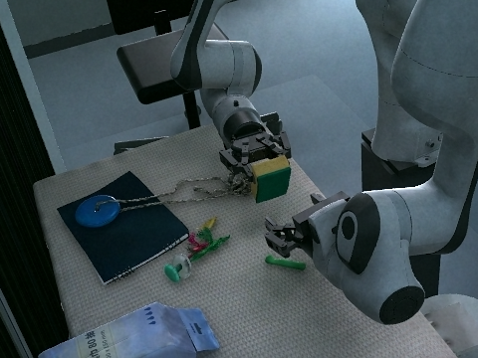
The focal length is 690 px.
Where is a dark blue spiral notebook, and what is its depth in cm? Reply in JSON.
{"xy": [141, 241], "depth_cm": 144.8}
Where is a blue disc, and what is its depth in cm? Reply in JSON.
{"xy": [104, 218], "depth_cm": 150.3}
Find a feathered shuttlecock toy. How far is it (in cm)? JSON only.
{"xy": [174, 273], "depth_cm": 132.4}
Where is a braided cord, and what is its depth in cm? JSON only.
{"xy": [238, 191], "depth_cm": 152.6}
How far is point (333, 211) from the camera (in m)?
1.014
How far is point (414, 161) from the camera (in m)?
1.495
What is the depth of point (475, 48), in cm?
74.3
